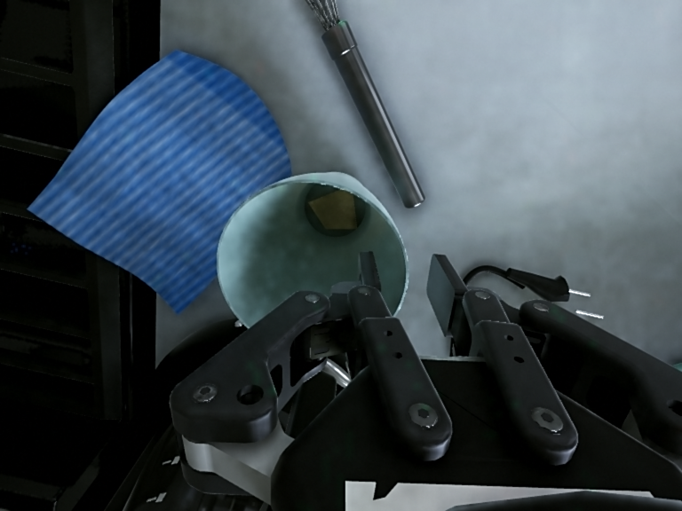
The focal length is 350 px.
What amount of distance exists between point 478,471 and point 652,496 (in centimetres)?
3.1

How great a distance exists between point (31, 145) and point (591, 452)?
33.8cm

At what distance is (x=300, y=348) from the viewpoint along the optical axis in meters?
0.12

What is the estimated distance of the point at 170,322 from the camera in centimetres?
33.5

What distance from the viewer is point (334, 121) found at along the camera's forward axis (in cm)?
25.7

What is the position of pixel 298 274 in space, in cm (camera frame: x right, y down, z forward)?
(-2.8, 1.3, 23.4)

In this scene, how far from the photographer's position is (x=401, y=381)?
0.260 feet

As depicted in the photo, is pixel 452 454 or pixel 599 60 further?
pixel 599 60

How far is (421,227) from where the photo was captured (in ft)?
0.93

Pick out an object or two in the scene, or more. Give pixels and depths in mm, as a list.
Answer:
- cardboard scrap [342, 205]: 272 mm
- blue cloth [139, 145]: 240 mm
- stove grates [105, 322]: 301 mm
- silver whisk [351, 64]: 219 mm

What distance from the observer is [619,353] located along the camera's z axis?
0.10m

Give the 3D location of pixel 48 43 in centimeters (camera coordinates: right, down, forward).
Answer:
(-23.2, -16.8, 28.1)

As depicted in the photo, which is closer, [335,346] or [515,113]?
[335,346]

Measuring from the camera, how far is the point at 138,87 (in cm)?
23.4

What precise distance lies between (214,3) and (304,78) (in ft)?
0.24

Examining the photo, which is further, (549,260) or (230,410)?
(549,260)

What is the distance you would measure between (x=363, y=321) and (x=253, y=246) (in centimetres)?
11.7

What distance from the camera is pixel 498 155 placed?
0.26 metres
